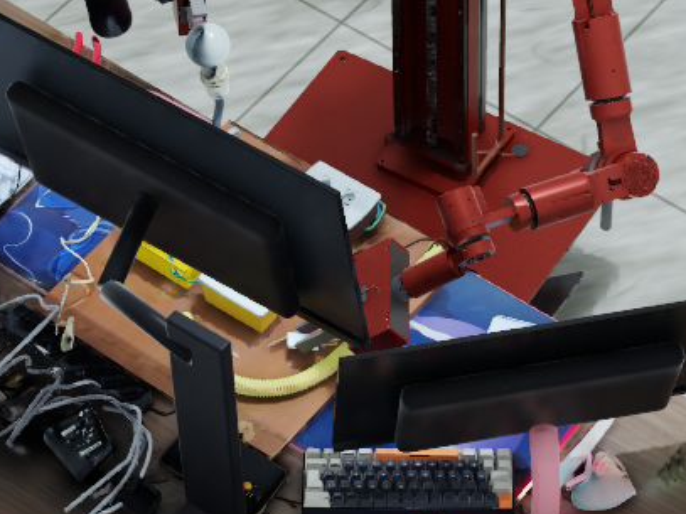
Looking at this photo, what's the depth of the point at 509,59? Tell me briefly.
The depth at the point at 509,59 is 5.85 m.
Estimate how far from the lens the power brick located at 75,442 is. Answer in a sentence.
The camera is separated from the power brick located at 75,442 by 4.36 m.
Looking at this photo, what's the depth of the point at 160,231? Answer in a sentence.
Relative to the camera, the point at 160,231 sits at a depth of 4.25 m.
Is the keyboard located at 356,494 further back in the scene than the point at 643,125? Yes or no?
No
depth of the yellow conduit located at 270,386
Answer in a sentence.
The yellow conduit located at 270,386 sits 4.39 m from the camera.
From where this photo was taken, how far away is the point at 166,122? Answer in a sentence.
In this image, the depth of the point at 166,122 is roughly 4.06 m.
Taking 7 m as the threshold, is the desk lamp located at 213,54 beyond it from the camera? Yes or no?
No
